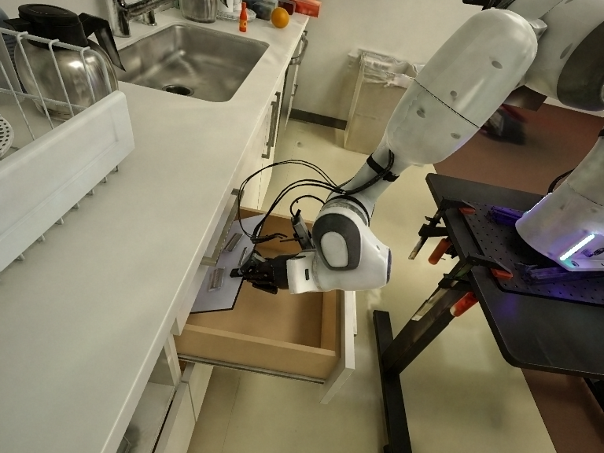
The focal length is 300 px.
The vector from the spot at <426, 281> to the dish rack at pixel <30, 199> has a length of 166.5 cm.
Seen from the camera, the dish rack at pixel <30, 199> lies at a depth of 35.2 cm.
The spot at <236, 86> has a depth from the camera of 127.7 cm.
